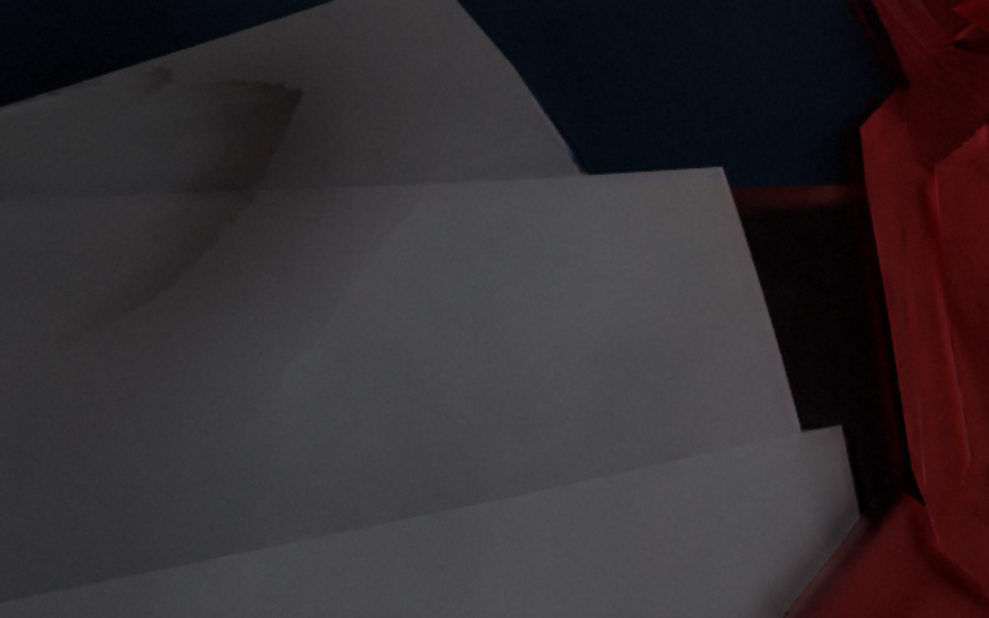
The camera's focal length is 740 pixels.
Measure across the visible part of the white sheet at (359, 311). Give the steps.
Actual size: about 5.5 cm
Opposite edges: (335, 187), (401, 520)
Apparent size = sqrt((401 - 335)^2 + (520 - 187)^2) = 339 px
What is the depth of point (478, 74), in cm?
14.0
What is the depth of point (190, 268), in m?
0.116
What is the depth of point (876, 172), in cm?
14.1
